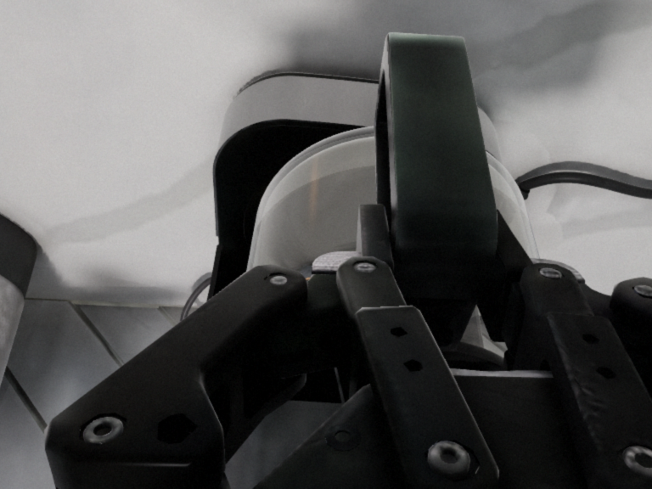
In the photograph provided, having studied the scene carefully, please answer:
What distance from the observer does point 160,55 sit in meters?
0.278

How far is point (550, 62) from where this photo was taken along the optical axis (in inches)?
10.69

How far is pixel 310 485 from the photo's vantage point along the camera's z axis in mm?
76

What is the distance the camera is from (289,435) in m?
0.158

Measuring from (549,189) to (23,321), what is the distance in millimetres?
371

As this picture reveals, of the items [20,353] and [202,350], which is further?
[20,353]

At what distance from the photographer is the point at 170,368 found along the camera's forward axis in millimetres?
93

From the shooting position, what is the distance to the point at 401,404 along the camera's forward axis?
80 millimetres

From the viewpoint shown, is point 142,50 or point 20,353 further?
point 20,353

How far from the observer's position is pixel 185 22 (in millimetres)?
265

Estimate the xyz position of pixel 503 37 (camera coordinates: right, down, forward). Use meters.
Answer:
(0.081, -0.095, 0.263)

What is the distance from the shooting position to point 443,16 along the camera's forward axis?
0.257 m

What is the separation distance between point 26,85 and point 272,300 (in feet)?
0.809

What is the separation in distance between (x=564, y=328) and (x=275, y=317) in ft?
0.172

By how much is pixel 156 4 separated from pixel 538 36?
17.2cm

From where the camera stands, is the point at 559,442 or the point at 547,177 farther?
the point at 547,177

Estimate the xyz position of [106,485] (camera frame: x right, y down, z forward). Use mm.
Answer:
(-29, 32, 78)
